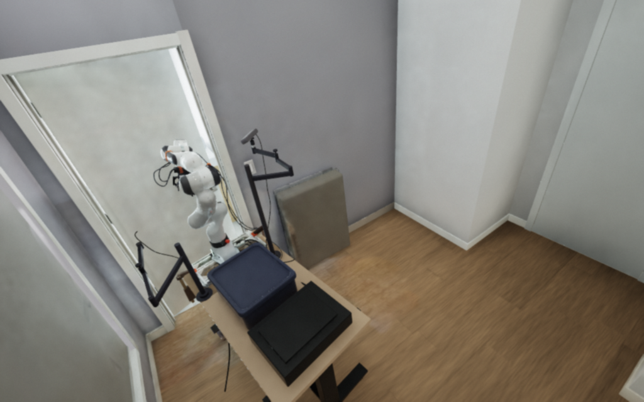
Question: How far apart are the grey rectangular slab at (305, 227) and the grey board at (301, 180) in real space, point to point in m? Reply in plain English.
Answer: It comes to 0.43 metres.

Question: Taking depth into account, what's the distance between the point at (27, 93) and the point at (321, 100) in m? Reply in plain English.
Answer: approx 1.78 metres

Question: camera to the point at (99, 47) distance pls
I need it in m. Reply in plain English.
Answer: Looks like 1.51 metres.

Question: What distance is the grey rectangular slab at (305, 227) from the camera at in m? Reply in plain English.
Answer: Estimated at 2.65 metres.

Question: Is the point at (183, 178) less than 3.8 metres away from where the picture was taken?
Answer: Yes.

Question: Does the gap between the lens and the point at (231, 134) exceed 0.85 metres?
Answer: Yes.

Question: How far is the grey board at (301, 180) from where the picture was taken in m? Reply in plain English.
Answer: Maybe 2.58 metres.

